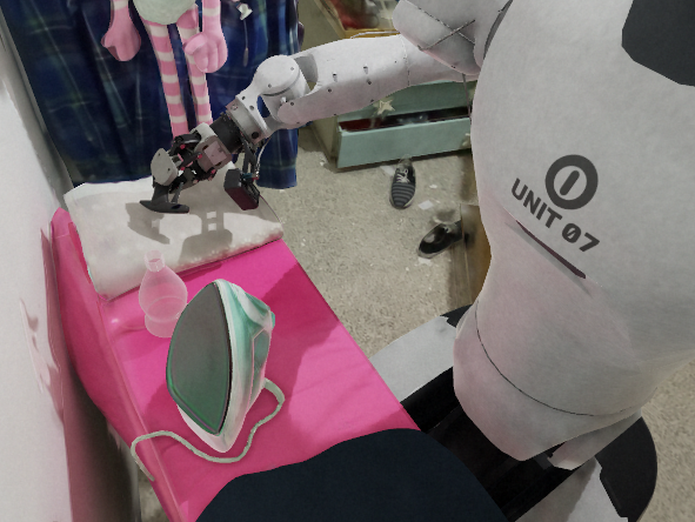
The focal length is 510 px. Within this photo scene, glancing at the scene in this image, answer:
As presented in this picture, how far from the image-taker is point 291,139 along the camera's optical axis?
3.946ft

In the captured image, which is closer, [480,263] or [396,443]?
[396,443]

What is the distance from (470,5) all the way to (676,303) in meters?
0.307

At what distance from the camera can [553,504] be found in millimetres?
1063

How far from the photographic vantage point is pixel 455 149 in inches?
92.50

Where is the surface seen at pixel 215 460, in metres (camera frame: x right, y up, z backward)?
(-0.166, -0.249, -0.642)

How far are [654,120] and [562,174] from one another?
0.197 feet

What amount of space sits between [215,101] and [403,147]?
1.297m

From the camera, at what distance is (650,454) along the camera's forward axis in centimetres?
117.6

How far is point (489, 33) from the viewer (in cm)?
44.9

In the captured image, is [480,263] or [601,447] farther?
[480,263]

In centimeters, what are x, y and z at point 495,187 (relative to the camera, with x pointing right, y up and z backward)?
(11.6, 5.8, -40.2)

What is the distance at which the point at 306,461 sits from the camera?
65.5cm

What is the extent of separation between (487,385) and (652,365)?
227mm

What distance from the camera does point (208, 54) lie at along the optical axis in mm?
856

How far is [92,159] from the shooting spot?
1.036 metres

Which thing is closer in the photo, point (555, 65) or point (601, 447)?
point (555, 65)
